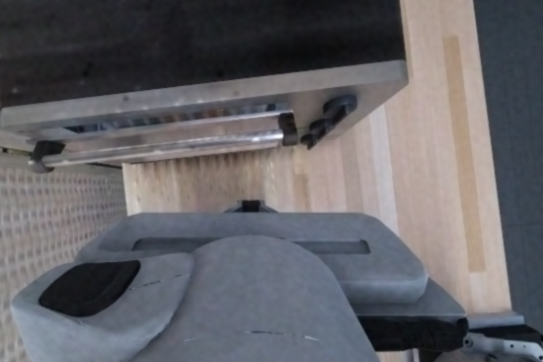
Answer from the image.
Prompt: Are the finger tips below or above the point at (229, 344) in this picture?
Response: Above.

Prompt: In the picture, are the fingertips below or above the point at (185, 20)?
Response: Below.

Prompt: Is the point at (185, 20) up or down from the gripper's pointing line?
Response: Up.

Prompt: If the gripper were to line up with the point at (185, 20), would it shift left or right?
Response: Left.

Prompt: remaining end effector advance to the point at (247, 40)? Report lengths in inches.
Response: 0.9 inches.

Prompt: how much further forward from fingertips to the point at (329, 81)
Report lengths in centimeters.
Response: 0.9 centimeters.

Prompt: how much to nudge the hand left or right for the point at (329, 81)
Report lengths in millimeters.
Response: 74 millimeters to the right.

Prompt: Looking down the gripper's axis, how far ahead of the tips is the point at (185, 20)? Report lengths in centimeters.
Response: 3.0 centimeters.

